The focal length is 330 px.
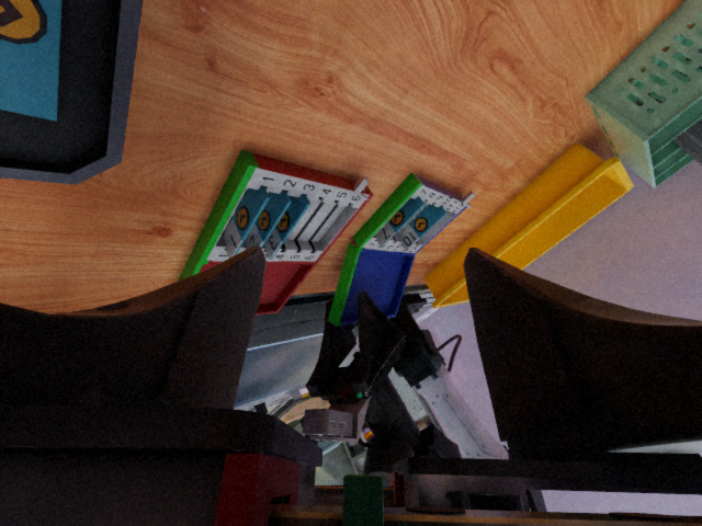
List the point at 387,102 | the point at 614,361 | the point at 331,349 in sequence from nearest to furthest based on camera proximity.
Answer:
the point at 614,361, the point at 387,102, the point at 331,349

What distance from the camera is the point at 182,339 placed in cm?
8.5

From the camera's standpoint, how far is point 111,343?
0.205 ft

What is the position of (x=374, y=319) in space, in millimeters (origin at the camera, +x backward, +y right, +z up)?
(-435, 31, -74)

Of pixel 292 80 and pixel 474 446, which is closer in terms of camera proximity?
pixel 292 80

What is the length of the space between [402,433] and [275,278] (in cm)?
25.3

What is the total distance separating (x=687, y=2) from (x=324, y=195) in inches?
17.23

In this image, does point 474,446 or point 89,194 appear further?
point 474,446

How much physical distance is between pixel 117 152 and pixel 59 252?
0.489 feet

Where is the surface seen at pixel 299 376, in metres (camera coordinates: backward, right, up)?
(-0.867, -0.133, -0.296)

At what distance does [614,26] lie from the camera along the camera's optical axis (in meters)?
0.333

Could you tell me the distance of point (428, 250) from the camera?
1.918 feet

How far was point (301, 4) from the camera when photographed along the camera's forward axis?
18.8 cm

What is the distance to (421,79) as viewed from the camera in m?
0.272

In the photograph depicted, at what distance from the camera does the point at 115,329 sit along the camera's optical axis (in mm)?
63

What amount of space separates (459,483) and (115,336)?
0.073 m

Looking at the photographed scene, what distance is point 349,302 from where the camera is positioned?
18.14 inches
